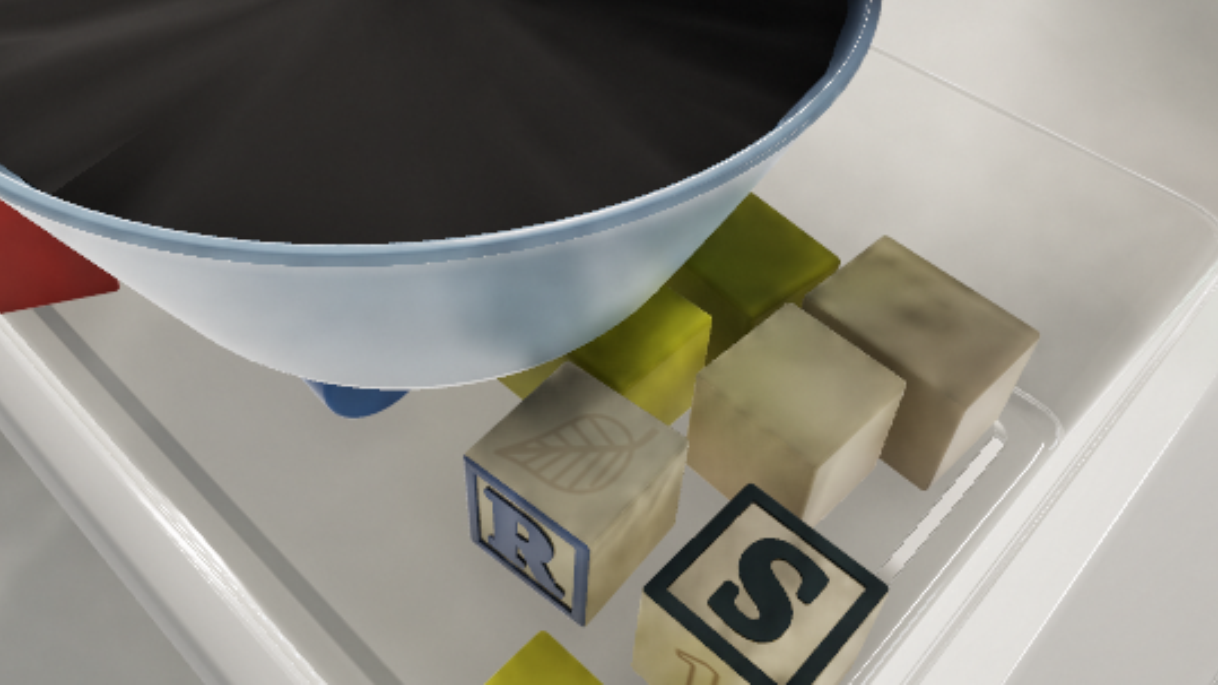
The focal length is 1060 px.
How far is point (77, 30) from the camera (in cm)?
17.4
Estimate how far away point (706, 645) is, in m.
0.17
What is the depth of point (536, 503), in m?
0.18
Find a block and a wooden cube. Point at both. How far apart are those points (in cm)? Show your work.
Block: at (568, 498), depth ≈ 18.6 cm
Wooden cube: at (828, 426), depth ≈ 19.9 cm
Difference in the image plane ≈ 5.0 cm
Depth difference = 19.9 − 18.6 = 1.3 cm
Total distance = √(difference in the image plane² + depth difference²) = √(5.0² + 1.3²) = 5.2 cm
